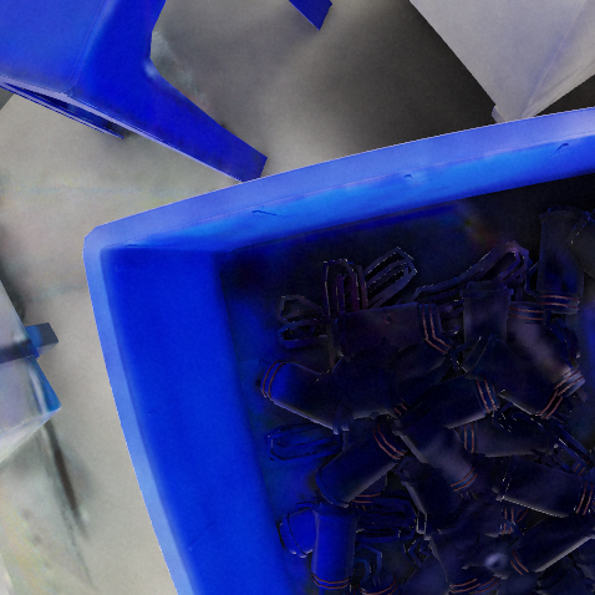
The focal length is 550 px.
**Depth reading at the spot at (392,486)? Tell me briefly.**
It's about 487 mm away.

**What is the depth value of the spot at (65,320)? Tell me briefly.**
Approximately 1067 mm.

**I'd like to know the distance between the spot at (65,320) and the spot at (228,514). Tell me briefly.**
Estimated: 760 mm.

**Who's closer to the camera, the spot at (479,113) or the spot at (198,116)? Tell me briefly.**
The spot at (198,116) is closer.

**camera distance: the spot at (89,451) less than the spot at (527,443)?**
No.

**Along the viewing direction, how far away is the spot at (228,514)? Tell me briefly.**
Close to 446 mm.

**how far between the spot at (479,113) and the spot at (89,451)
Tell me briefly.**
roughly 996 mm

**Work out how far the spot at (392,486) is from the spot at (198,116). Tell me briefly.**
504 mm

